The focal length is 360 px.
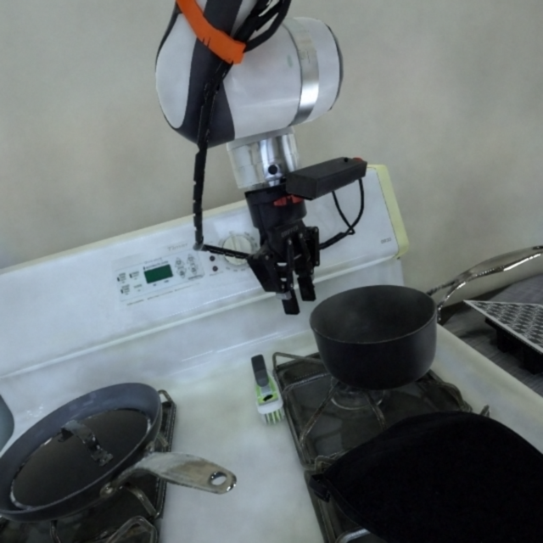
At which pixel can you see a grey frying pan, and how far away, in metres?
[132,396], 0.553 metres

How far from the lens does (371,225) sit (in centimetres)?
64.0

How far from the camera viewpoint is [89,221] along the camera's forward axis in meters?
0.790

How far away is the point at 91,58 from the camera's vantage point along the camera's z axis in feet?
2.317

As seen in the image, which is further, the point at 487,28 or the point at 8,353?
the point at 487,28

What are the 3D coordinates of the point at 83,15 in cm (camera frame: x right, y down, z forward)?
(-35.3, -48.0, 68.5)

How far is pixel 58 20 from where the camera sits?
0.681m

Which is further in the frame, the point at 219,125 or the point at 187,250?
the point at 187,250

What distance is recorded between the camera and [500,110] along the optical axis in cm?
87.6

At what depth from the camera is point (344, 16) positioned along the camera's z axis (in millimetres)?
761

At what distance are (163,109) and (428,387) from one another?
0.487 m

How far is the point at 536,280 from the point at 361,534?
37.96 inches

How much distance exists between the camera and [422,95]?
83.4 centimetres

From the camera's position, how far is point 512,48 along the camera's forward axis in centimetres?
83.9

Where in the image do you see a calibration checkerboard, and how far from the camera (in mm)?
(506, 322), 754 mm

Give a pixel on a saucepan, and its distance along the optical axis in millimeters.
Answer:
[405,322], 564 millimeters

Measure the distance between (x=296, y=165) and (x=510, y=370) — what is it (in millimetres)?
610

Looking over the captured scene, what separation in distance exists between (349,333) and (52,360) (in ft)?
1.610

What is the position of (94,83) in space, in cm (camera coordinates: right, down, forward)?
(-34.8, -37.0, 71.9)

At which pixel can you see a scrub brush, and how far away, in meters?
(266, 401), 0.515 meters

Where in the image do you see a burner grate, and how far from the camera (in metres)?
(153, 517), 0.413 metres
